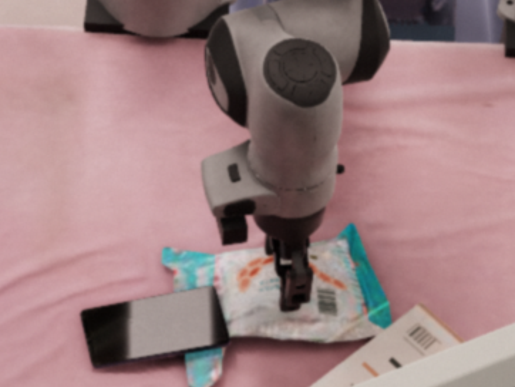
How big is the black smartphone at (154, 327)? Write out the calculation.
Real size ≈ 14.7 cm
Edge pixels: (86, 341), (223, 315)
Size in pixels = √((223 - 86)² + (341 - 315)²) = 139 px
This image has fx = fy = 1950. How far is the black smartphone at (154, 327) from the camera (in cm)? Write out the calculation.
Distance = focal length · real size / size in pixels = 1950 · 14.7 / 139 = 206.2 cm
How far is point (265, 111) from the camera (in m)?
1.811
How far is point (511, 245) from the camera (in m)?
2.155
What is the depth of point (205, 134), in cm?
223.3
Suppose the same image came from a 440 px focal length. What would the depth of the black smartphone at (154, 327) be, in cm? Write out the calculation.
Distance = focal length · real size / size in pixels = 440 · 14.7 / 139 = 46.5 cm
